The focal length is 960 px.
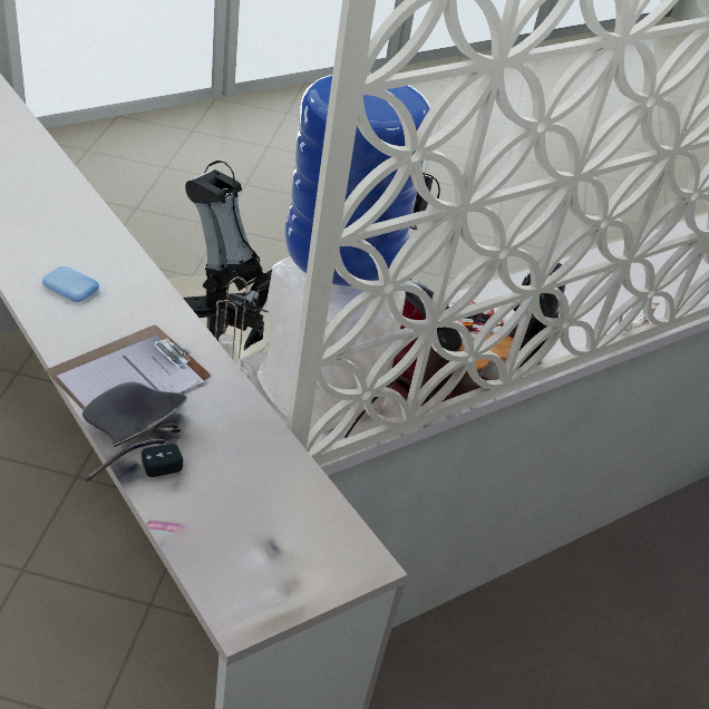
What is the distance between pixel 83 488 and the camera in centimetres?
352.5

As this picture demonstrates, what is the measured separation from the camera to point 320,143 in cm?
202.0

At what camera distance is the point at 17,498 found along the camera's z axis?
3442mm

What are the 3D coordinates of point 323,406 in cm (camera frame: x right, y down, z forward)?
(-7.8, 13.1, 240.7)

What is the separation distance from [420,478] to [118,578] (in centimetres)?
121.1

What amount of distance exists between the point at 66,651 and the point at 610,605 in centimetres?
191.6

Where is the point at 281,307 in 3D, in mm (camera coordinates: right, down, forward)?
(-182, -116, 2377)

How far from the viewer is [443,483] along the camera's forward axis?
2.811 metres

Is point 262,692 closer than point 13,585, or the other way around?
point 262,692

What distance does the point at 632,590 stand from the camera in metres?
3.532

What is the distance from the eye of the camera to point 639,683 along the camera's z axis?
10.569 ft

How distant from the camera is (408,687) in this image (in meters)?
3.077

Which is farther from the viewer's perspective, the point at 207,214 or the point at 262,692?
the point at 207,214

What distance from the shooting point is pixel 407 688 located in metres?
3.074

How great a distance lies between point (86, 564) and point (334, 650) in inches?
61.78

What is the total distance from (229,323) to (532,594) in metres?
1.595

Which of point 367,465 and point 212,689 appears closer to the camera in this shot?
point 367,465
